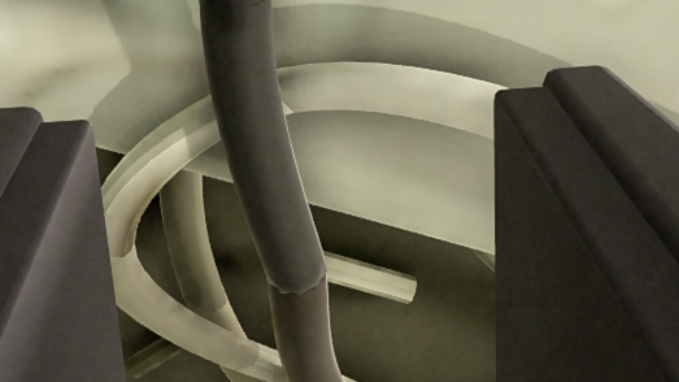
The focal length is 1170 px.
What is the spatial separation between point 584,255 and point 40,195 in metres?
0.027

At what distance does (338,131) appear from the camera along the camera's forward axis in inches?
4.71

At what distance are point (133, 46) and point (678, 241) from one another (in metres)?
0.078

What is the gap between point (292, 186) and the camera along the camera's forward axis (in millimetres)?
109

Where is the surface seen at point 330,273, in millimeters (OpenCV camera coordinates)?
(-1, 11, 160)

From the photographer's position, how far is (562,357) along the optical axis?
5.8cm

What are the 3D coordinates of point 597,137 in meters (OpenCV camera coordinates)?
(0.013, -0.003, 0.061)

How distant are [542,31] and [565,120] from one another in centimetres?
4.9

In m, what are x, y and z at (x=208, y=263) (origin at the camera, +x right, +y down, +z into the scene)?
(-0.017, 0.010, 0.156)

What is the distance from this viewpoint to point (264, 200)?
10.9 cm

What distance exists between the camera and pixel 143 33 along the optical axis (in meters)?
0.116

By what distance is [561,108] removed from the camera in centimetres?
6.7

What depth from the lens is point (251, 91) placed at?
0.102 metres

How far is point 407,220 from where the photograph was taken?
4.87 inches

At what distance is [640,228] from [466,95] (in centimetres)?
5.6

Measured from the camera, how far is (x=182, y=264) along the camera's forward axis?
6.16 inches

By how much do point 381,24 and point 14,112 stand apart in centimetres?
5.1

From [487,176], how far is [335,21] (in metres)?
0.022
